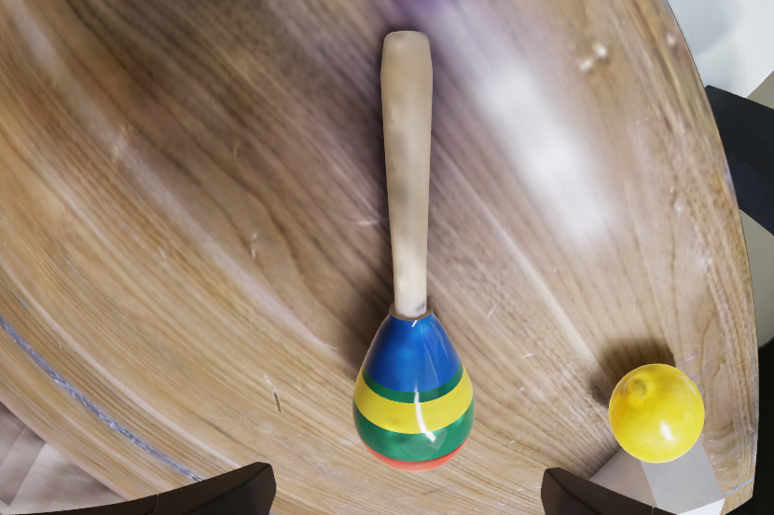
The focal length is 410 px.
### fingers to the yellow lemon how far
Measure in cm. Roughly is fine. Format: JSON
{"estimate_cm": 15}

### The multicoloured maraca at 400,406 or the spot at 292,512: which one is nearer the fingertips? Format: JSON
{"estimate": "multicoloured maraca"}

### The spot at 677,234: how do the jaws need to move on all three axes to get there? Measure in cm. Roughly is fine. Format: JSON Count right and down and forward as positive.
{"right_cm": 13, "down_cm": -5, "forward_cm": 9}

